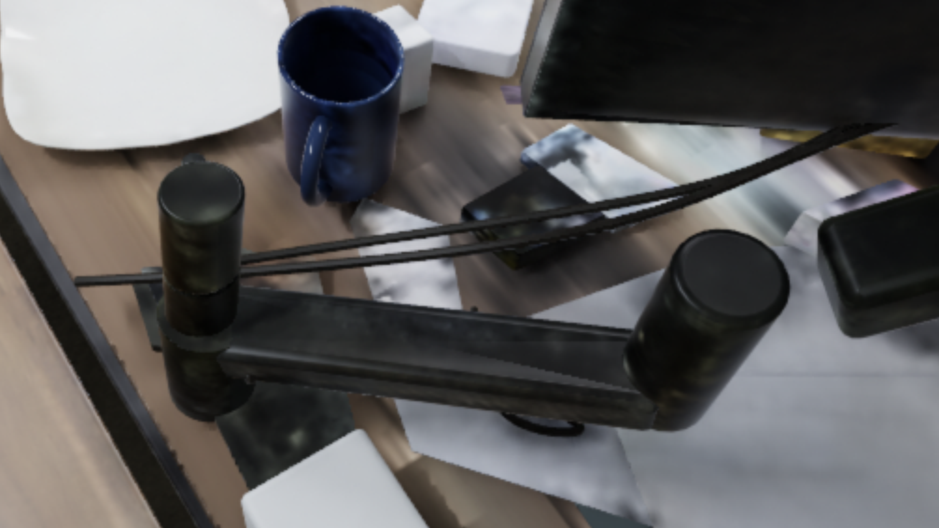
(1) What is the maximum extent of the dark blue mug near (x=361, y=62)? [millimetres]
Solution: It's about 124 mm long.
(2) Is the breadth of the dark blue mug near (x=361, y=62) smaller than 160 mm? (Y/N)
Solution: Y
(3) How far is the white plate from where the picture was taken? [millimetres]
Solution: Somewhere near 706 mm.
